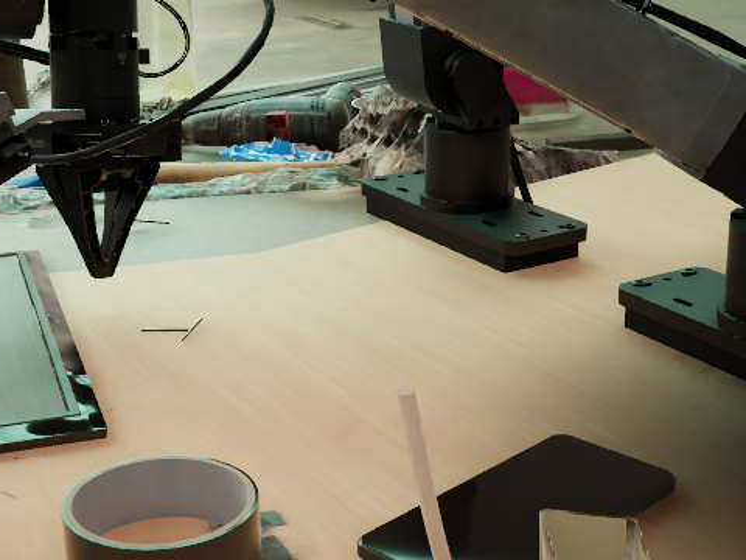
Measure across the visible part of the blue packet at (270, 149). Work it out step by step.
Actual span ≈ 9.4 cm
Opposite edges: (225, 149), (318, 149)
Span in the image = 318 − 225 = 93 px
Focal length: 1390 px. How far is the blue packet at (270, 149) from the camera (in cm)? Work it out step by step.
Depth = focal length × actual span ÷ span in the image = 1390 × 9.4 ÷ 93 = 140.5 cm
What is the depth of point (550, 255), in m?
0.958
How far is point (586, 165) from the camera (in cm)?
119.9
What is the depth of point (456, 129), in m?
0.987
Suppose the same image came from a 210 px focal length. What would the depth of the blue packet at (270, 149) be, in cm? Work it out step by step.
Depth = focal length × actual span ÷ span in the image = 210 × 9.4 ÷ 93 = 21.2 cm
